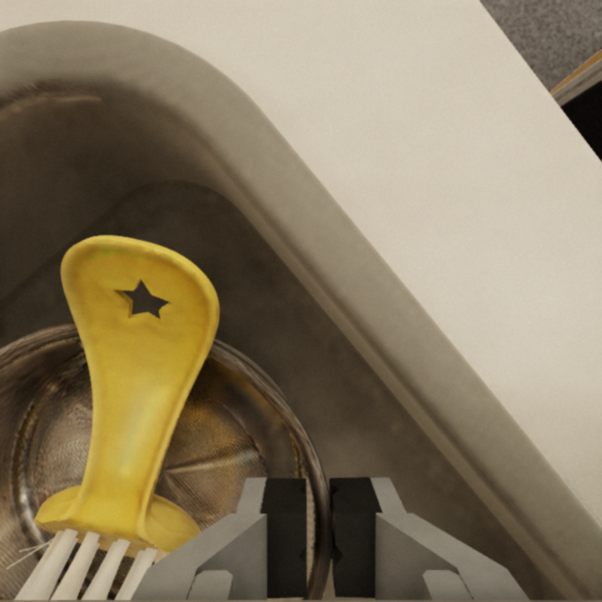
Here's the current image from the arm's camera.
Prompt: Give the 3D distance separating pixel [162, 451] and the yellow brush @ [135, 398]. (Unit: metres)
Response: 0.013 metres.

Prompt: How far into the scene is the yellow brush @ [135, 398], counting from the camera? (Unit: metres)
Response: 0.085 metres.

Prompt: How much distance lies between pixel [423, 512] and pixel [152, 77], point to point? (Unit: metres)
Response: 0.162 metres.

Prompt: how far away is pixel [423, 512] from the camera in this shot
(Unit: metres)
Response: 0.146 metres.

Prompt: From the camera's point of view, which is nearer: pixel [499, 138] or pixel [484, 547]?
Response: Pixel [499, 138].

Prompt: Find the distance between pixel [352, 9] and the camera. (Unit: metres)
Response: 0.073 metres.

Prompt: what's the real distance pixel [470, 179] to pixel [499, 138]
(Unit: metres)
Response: 0.010 metres.

